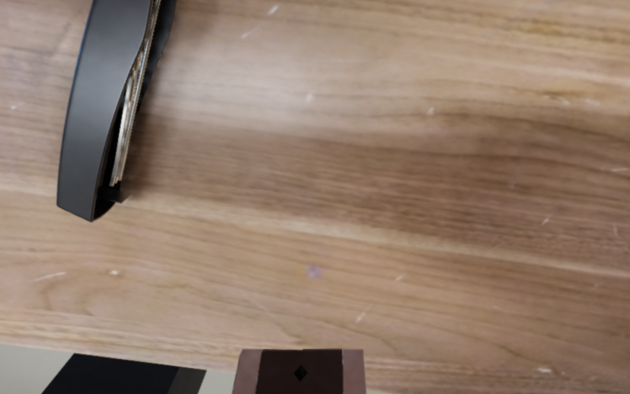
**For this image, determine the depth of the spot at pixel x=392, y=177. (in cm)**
25.1 centimeters

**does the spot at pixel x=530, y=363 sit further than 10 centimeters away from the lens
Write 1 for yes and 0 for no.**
1

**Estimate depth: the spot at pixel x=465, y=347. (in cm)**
28.8 centimeters

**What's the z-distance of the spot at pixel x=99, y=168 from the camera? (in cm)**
22.2 centimeters

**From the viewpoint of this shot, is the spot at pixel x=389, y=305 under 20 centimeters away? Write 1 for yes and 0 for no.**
0

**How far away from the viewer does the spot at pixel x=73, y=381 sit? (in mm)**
578 millimeters

